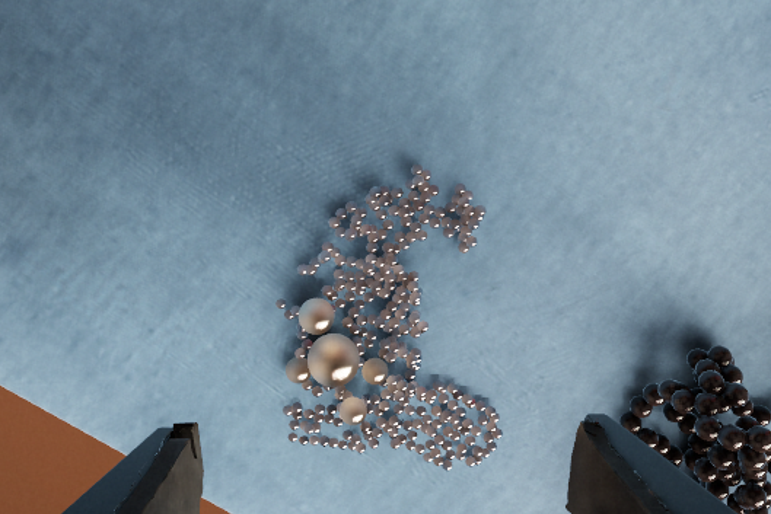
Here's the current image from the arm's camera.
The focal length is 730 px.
**For the next grasp on the black bead necklace at pixel (746,460), shift left or shift right?**
Right.

**What is the distance that the fingertips are from the beaded necklace at pixel (330,361)?**
Around 0.022 m.

**Which direction, left or right, aligns the end effector with pixel (625,66)?**
Right.

